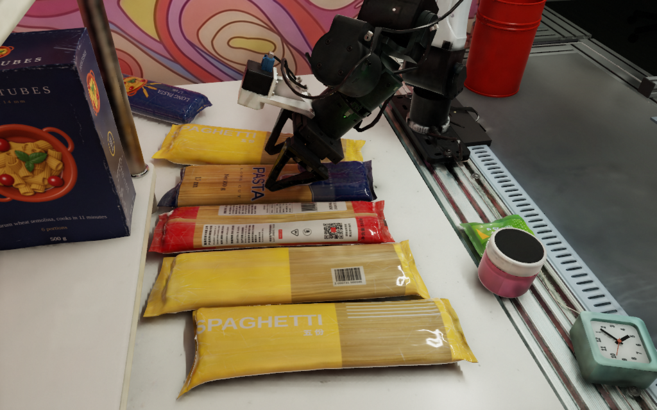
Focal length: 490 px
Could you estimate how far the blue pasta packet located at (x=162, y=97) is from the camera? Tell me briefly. I'd say 80.9 centimetres.
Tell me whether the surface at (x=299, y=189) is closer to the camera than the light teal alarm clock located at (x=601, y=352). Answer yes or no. no
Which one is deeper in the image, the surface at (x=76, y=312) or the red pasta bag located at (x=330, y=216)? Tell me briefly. The red pasta bag located at (x=330, y=216) is farther.
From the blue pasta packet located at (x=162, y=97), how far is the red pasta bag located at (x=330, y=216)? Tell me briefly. I get 39.7 centimetres.
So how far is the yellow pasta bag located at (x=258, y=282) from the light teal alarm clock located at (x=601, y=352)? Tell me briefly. It's about 35.2 centimetres.
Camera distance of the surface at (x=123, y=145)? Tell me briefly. The depth is 56.8 centimetres.
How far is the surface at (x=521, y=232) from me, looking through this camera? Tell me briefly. Around 55.5 centimetres.
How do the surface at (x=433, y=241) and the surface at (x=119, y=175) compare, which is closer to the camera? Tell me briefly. That's the surface at (x=119, y=175).
